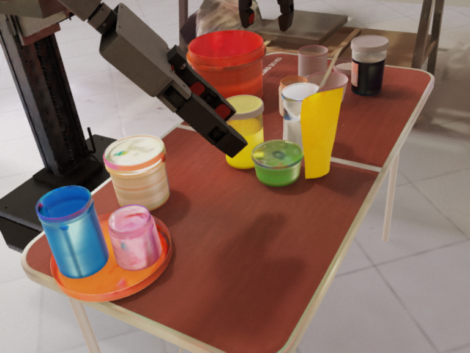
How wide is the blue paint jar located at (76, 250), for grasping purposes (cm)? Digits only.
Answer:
10
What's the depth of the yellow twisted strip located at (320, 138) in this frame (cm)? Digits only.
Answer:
112
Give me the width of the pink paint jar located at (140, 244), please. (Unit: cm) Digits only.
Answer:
9
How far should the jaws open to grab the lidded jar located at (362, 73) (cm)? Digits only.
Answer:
9
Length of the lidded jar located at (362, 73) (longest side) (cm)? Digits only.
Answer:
13
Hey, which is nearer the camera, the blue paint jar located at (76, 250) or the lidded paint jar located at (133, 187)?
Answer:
blue paint jar
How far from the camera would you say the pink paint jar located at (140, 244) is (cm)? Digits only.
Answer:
93
